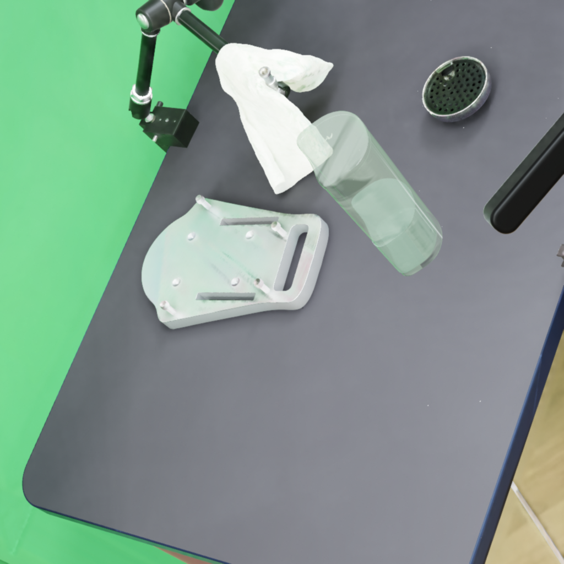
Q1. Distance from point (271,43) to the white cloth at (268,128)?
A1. 0.9 ft

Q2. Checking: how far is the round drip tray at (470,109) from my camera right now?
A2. 5.8 ft

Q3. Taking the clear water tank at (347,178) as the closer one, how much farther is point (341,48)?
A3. 1.3 ft

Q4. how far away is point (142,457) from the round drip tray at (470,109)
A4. 2.0 ft

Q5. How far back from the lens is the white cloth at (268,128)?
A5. 6.0 ft

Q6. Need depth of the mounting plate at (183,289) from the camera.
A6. 6.2 ft

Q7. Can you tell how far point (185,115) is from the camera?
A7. 6.7 ft

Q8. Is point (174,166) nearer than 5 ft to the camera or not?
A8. No

